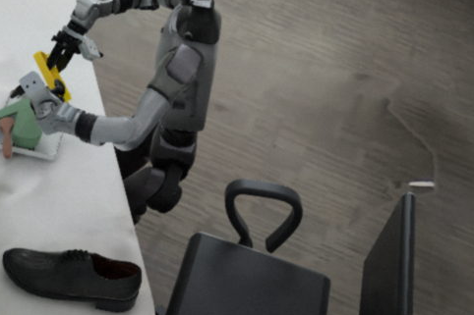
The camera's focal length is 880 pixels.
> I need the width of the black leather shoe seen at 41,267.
0.11m
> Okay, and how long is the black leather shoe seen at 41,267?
0.29m
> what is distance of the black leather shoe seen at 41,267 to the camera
1.83m
